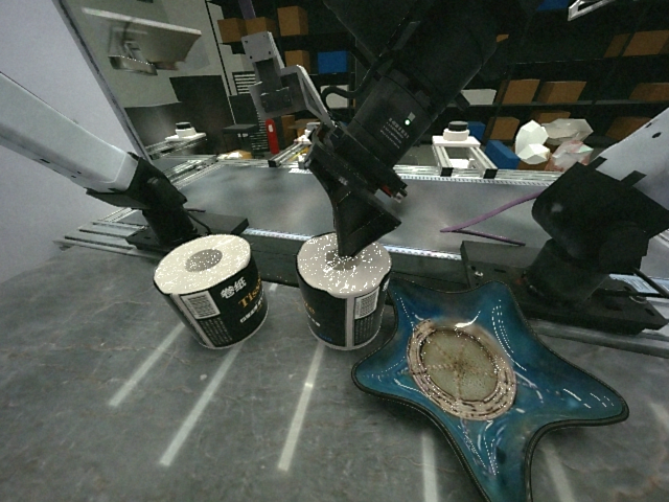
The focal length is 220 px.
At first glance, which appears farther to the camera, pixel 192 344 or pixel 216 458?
pixel 192 344

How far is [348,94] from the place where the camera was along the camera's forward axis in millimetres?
191

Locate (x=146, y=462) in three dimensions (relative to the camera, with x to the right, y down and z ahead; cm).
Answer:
(-16.5, 18.6, 19.7)

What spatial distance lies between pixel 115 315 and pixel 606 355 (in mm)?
630

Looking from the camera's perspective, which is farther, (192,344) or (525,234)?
(525,234)

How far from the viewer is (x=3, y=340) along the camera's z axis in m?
0.30

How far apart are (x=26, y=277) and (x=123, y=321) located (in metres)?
0.27

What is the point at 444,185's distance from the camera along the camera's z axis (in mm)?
624

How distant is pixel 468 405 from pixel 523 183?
65.7 centimetres

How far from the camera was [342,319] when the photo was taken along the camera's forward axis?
227 millimetres

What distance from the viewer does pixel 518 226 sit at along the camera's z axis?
453mm

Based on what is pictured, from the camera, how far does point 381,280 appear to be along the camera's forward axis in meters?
0.21

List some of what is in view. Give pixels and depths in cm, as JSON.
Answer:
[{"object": "dark wrapped paper roll", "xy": [352, 321], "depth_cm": 22.9}, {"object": "blue starfish shaped dish", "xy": [494, 412], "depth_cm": 20.6}]

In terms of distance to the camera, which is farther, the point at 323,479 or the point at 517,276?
the point at 517,276

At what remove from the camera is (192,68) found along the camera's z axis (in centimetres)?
97.6

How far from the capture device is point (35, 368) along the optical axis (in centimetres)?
26.8

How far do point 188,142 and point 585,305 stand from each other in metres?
1.46

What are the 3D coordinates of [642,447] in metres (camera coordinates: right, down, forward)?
(0.263, 0.168, 0.191)
